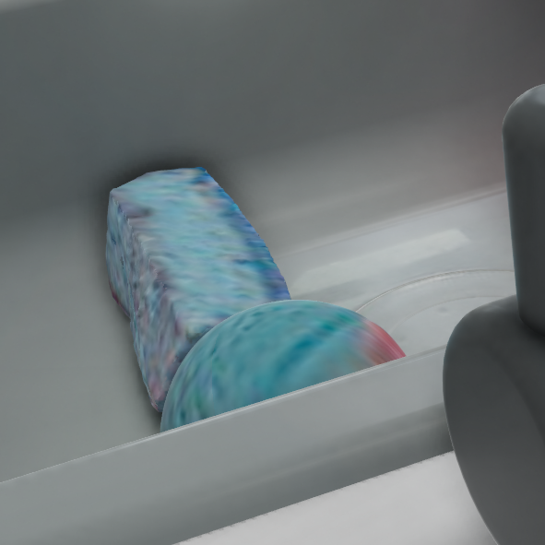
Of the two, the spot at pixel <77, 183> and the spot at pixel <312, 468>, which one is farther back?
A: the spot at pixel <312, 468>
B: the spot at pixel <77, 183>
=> B
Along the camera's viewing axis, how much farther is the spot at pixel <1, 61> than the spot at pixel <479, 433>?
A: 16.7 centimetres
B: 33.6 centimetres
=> A
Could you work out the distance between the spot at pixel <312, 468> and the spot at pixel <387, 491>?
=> 0.8 centimetres
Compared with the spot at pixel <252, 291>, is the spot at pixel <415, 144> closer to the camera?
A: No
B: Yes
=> A
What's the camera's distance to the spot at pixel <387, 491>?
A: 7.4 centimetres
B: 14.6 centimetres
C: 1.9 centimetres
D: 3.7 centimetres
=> B
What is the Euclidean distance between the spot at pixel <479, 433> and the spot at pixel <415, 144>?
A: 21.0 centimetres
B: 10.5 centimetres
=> A
